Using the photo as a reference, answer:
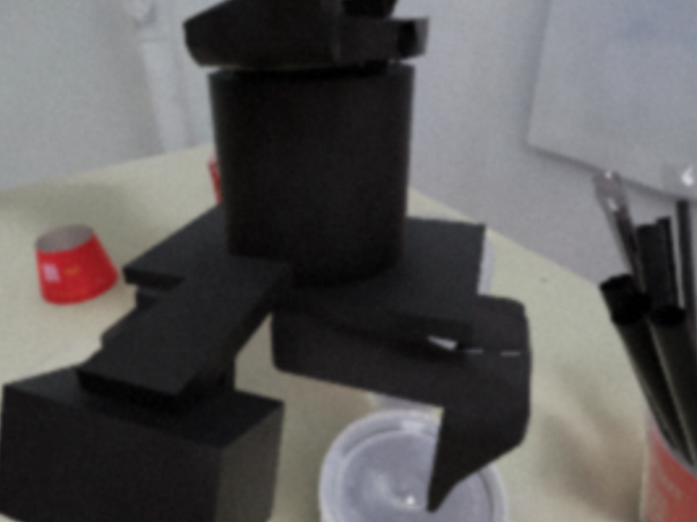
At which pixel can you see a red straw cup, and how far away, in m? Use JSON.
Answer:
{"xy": [682, 518], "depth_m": 0.267}

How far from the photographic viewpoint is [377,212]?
0.436ft

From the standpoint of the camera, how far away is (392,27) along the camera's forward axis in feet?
0.367

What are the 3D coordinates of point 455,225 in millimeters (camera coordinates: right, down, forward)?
(33, -13, 176)

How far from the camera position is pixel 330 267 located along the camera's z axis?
0.133 meters

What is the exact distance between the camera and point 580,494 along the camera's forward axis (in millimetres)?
327

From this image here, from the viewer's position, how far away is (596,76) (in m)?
1.297

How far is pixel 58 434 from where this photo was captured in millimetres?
75

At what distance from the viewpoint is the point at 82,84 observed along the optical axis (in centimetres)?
148.4

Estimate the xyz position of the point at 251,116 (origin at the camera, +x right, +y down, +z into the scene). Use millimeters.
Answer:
(-25, -35, 117)

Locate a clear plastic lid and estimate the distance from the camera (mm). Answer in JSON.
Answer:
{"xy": [361, 489], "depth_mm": 280}

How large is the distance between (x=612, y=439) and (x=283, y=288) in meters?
0.333

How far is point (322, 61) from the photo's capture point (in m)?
0.103
